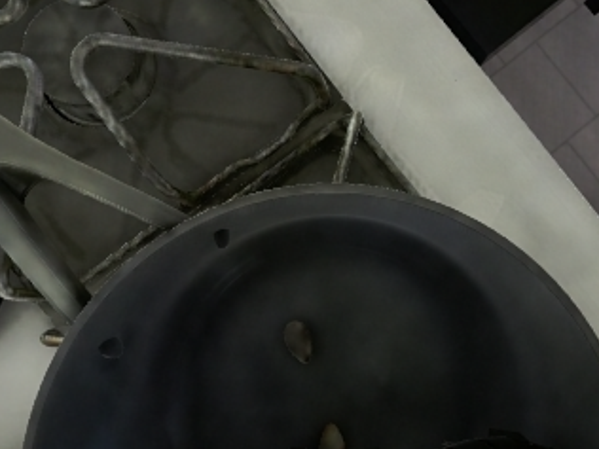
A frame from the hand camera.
depth of pixel (x=107, y=196)
(in cm) 10.9
How far does the camera sit from the grate located at (x=353, y=129) (cm)? 19.4
what is distance of pixel (x=395, y=444) to the camera
(in cm) 17.2
Along the viewing direction, how far away is pixel (x=133, y=131) (cm)? 26.3
Which one is closer up, pixel (x=524, y=86) or pixel (x=205, y=74)? pixel (x=205, y=74)
Pixel (x=395, y=444) is how far from the grate located at (x=353, y=129) (cm)? 15.8
Pixel (x=18, y=42) — depth (cm)? 28.0
